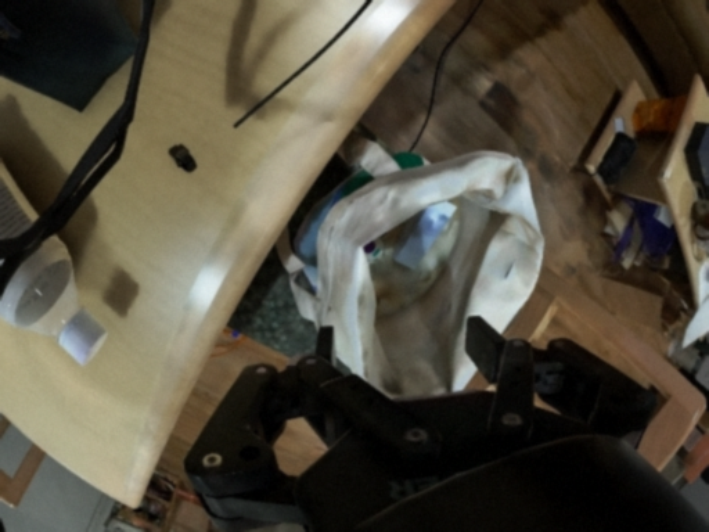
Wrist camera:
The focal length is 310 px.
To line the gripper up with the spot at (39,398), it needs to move 38.1 cm left.
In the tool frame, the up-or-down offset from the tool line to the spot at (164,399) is 7.5 cm down.
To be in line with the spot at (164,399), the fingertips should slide 17.6 cm left.
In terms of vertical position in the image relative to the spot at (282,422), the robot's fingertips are further up.
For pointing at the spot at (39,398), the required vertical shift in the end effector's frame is down.
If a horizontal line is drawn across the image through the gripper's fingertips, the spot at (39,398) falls below it.
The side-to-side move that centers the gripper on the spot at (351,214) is 2.5 cm left.
